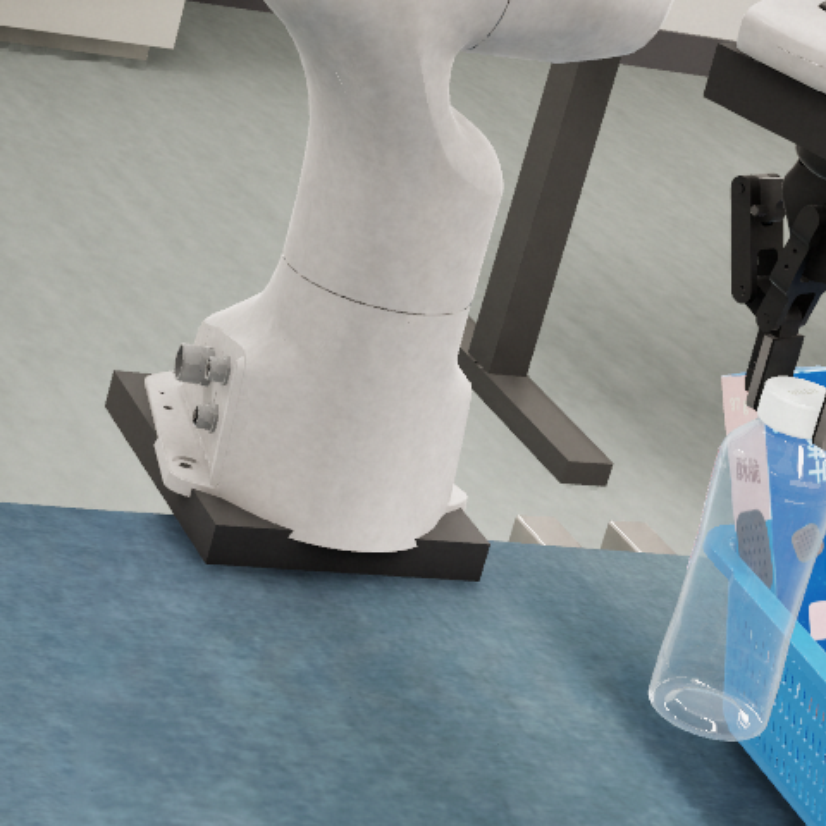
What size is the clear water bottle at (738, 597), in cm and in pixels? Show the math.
Real size ≈ 15.3 cm
Edges: (696, 734), (790, 435)
Size in the image = √((790 − 696)² + (734 − 435)²) = 313 px
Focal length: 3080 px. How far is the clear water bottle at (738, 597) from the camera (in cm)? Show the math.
Distance = focal length × real size / size in the image = 3080 × 15.3 / 313 = 150.6 cm
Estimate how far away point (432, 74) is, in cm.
162.9
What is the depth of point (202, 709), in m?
1.549
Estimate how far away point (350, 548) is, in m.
1.722
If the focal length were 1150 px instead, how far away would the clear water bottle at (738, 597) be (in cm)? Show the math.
Distance = focal length × real size / size in the image = 1150 × 15.3 / 313 = 56.2 cm
